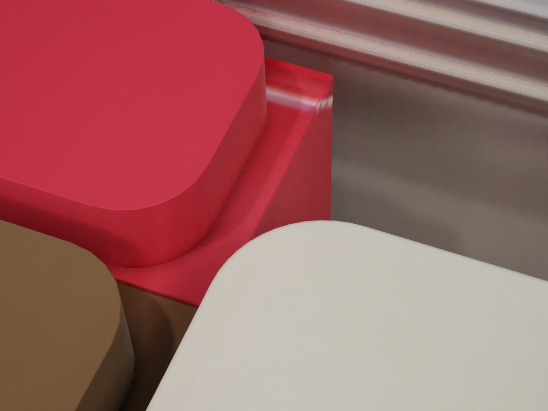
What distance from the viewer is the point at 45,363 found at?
1.383 ft

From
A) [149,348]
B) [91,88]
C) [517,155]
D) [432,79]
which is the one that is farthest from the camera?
[517,155]

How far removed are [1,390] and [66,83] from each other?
0.146 metres

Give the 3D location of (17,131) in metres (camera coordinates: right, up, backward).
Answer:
(-0.105, 0.030, -0.488)

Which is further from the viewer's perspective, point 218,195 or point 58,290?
point 218,195

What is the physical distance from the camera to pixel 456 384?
0.338 m

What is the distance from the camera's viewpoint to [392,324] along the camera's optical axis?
35.1 centimetres

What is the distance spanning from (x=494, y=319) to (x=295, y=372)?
0.061m

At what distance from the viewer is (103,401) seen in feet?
1.426

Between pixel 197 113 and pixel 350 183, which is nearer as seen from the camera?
pixel 197 113

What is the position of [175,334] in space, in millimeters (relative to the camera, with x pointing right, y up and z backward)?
(-40, -52, -474)

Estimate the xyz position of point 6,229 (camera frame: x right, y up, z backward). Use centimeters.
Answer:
(-10.3, -0.9, -45.8)

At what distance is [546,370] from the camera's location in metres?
0.340

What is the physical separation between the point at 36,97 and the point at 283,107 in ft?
0.375

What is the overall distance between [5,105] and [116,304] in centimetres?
11.4

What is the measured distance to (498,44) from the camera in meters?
0.521

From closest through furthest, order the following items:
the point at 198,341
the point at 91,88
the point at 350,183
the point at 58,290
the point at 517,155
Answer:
1. the point at 198,341
2. the point at 58,290
3. the point at 91,88
4. the point at 517,155
5. the point at 350,183

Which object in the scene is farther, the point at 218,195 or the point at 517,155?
the point at 517,155

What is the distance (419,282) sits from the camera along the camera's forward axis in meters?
0.360

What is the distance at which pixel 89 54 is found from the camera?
1.684ft

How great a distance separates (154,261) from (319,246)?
13.9 centimetres

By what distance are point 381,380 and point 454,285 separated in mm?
40

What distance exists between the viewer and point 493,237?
28.89 inches
